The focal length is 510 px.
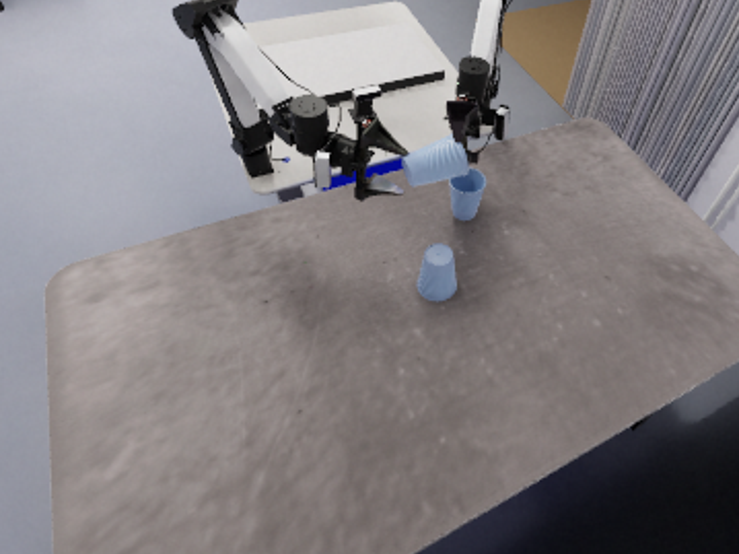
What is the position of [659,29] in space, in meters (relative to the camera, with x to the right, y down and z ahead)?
(1.128, -0.966, 1.727)

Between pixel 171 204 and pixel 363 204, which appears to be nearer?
pixel 363 204

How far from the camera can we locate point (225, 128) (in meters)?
2.559

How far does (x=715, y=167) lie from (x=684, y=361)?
123.4 centimetres

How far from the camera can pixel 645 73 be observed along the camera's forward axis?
1871mm

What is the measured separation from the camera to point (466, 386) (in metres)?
0.945

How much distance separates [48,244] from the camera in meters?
2.215

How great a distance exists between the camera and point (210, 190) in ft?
7.641

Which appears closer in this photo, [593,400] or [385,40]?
[593,400]

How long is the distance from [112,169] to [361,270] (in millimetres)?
1745

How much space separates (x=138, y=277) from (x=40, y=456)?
0.915 m

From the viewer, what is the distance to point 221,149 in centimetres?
247.6

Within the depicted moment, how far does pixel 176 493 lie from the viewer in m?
0.901

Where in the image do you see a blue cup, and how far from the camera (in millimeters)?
[433,289], 1025 millimeters

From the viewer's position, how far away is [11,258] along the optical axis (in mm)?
2186

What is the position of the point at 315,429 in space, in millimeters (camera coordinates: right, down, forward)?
(-76, 252, 932)

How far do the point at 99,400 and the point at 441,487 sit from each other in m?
0.592

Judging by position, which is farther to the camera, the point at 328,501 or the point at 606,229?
the point at 606,229
